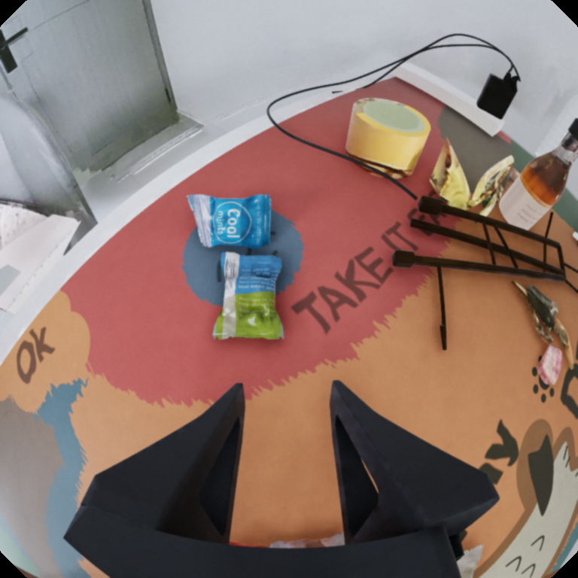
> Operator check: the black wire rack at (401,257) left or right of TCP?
Right
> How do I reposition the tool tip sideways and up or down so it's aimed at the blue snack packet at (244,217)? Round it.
Left: 3 cm; up: 6 cm
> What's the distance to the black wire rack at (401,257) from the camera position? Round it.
18 cm
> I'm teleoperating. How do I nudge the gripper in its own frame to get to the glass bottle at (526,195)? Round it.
Right: 24 cm; up: 10 cm; forward: 12 cm
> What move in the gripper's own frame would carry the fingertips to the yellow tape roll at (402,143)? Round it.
Right: 10 cm; up: 13 cm; forward: 14 cm
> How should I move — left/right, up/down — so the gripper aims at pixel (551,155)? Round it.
Right: 24 cm; up: 15 cm
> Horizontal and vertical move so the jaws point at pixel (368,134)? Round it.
Right: 7 cm; up: 13 cm
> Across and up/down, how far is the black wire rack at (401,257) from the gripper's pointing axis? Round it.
Right: 8 cm; up: 4 cm
